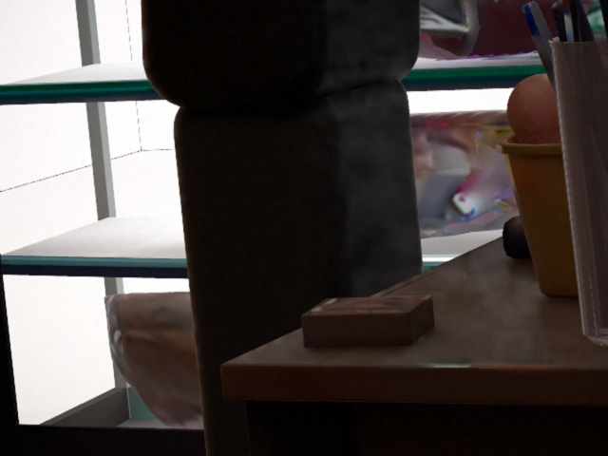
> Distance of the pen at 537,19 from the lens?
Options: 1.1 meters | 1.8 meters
1.1 meters
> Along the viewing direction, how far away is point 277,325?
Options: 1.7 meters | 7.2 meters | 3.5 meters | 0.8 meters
1.7 meters
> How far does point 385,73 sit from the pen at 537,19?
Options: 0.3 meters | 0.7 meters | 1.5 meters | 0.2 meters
0.7 meters
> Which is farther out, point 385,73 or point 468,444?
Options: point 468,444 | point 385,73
point 385,73
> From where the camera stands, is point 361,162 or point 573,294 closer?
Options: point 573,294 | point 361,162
point 573,294
